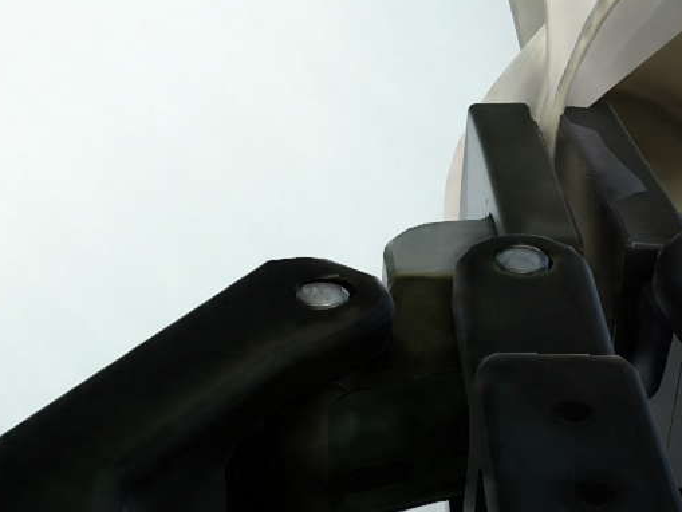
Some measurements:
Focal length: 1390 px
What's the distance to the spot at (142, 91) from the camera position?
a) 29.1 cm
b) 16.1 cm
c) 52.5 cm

c) 52.5 cm

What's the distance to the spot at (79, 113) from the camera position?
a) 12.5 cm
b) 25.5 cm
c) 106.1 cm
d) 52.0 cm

d) 52.0 cm

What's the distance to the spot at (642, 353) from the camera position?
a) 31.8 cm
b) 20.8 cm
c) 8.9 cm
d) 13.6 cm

d) 13.6 cm

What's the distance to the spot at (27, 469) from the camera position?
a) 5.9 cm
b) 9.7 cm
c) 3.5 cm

b) 9.7 cm

